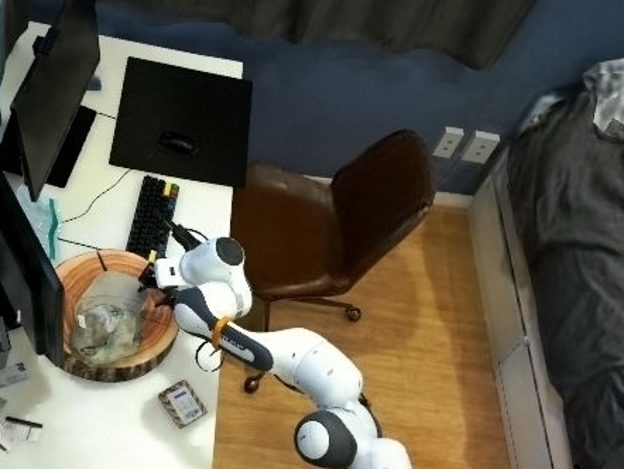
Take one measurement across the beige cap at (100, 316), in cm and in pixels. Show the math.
Actual span ≈ 16.7 cm
Edge pixels: (75, 311), (142, 325)
Span in the image = sqrt((142 - 75)^2 + (325 - 311)^2) = 68 px
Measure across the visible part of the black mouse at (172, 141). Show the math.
Actual span ≈ 12.0 cm
Edge pixels: (158, 137), (197, 148)
Span in the image = sqrt((197 - 158)^2 + (148 - 137)^2) = 41 px
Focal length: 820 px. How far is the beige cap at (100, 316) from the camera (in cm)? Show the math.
Depth = focal length * actual span / span in the image = 820 * 16.7 / 68 = 201.4 cm
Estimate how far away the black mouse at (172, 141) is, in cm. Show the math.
Depth = focal length * actual span / span in the image = 820 * 12.0 / 41 = 240.0 cm
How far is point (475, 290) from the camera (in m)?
3.373
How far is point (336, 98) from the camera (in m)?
3.006
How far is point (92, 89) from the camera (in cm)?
248.1
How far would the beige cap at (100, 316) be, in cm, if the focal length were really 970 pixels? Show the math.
Depth = focal length * actual span / span in the image = 970 * 16.7 / 68 = 238.2 cm
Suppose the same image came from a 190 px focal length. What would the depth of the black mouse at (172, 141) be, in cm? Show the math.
Depth = focal length * actual span / span in the image = 190 * 12.0 / 41 = 55.6 cm
